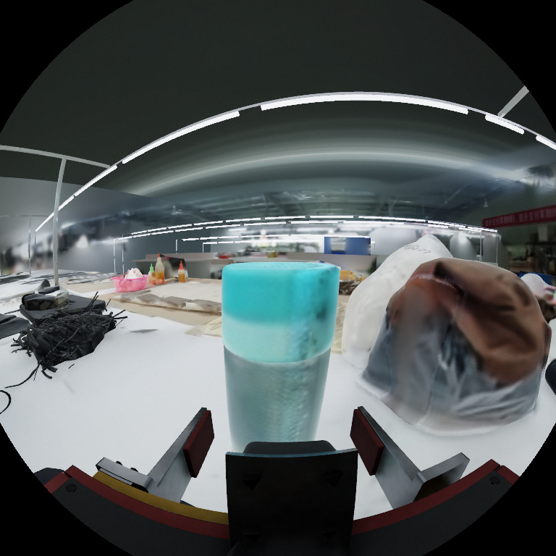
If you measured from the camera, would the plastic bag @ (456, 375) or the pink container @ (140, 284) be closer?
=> The plastic bag.
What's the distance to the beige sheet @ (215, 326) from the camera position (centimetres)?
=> 60 cm.
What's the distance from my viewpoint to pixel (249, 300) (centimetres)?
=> 10 cm.
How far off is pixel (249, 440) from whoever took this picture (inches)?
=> 4 in.
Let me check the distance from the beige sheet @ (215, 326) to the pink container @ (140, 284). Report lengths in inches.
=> 34 in.
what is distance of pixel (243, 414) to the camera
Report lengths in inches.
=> 4 in.
